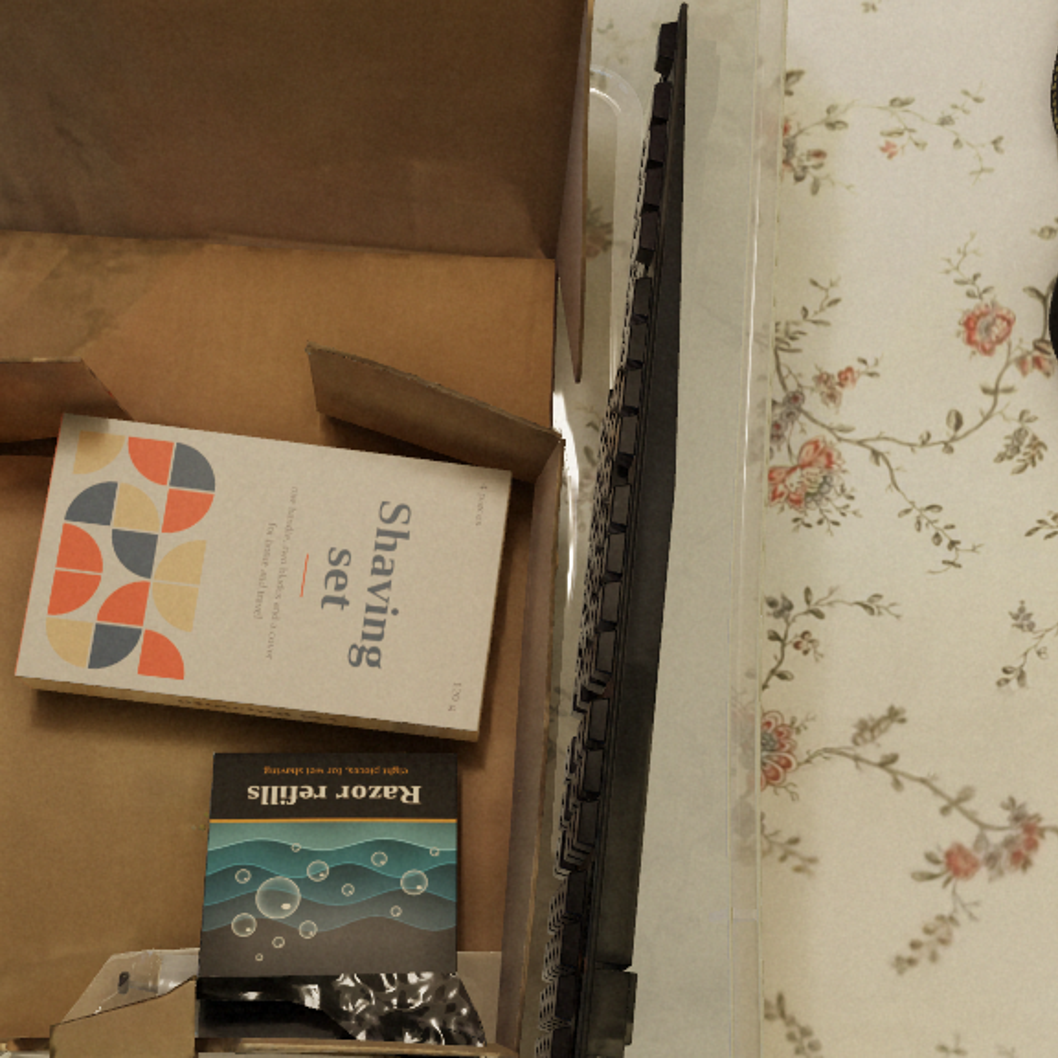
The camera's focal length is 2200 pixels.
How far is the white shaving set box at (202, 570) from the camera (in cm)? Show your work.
Physical span ~ 18.6 cm
Edge pixels: (37, 549), (495, 608)
Apparent span = sqrt((495 - 37)**2 + (608 - 549)**2) = 462 px
Distance from the camera = focal length * physical span / apparent span = 2200 * 18.6 / 462 = 88.6 cm
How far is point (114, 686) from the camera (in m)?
0.88
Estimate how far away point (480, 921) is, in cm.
90.4
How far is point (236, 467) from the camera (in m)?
0.90
